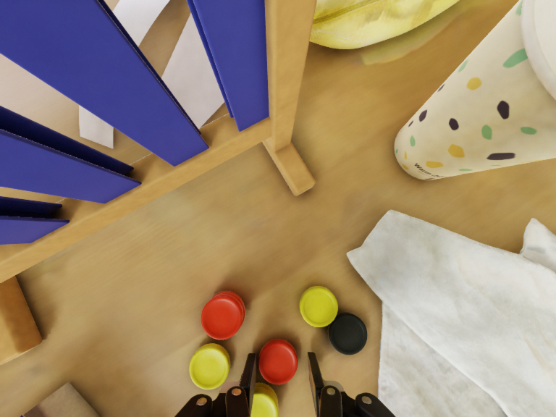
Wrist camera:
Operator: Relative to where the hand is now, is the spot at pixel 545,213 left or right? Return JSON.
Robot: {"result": "right"}
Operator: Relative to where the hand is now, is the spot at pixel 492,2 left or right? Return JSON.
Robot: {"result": "right"}
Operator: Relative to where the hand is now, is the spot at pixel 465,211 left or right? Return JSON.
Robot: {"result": "right"}
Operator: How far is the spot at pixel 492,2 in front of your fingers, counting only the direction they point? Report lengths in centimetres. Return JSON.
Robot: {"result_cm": 0.7}
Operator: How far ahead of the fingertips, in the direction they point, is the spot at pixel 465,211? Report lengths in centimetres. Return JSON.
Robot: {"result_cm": 0.6}
